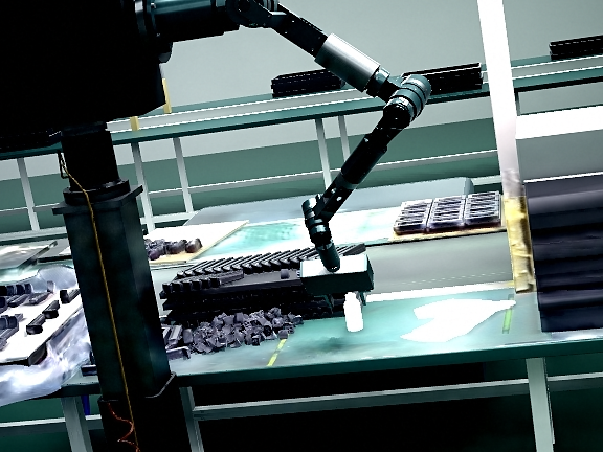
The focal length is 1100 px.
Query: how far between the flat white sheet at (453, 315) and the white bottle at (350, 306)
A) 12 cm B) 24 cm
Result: B
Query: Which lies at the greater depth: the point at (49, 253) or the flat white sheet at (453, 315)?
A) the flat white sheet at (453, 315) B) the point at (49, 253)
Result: B
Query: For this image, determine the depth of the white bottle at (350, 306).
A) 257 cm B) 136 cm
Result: A
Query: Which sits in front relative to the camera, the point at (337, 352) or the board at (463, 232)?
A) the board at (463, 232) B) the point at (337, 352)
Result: B
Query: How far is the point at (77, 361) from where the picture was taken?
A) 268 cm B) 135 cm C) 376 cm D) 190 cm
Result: A
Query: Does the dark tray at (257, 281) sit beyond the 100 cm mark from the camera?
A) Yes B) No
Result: A
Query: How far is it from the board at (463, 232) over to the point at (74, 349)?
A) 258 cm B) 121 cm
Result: B
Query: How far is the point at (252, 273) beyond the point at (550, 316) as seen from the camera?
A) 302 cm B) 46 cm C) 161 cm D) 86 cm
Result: B
